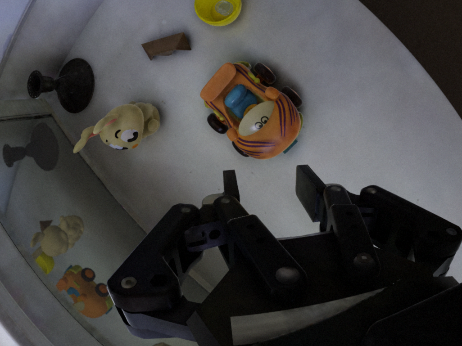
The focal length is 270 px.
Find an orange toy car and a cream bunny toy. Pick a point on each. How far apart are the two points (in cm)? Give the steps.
Orange toy car: pixel (242, 109), depth ~ 29.5 cm
Cream bunny toy: pixel (129, 132), depth ~ 28.2 cm
Offset in the image plane ~ 12.9 cm
Depth offset = 29.5 - 28.2 = 1.3 cm
Total distance = sqrt(offset in the image plane**2 + depth offset**2) = sqrt(12.9**2 + 1.3**2) = 13.0 cm
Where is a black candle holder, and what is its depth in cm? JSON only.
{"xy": [70, 83], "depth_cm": 36.5}
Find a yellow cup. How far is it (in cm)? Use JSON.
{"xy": [205, 6], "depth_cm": 31.9}
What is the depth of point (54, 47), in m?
0.350
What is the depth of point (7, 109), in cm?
32.1
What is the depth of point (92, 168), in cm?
39.7
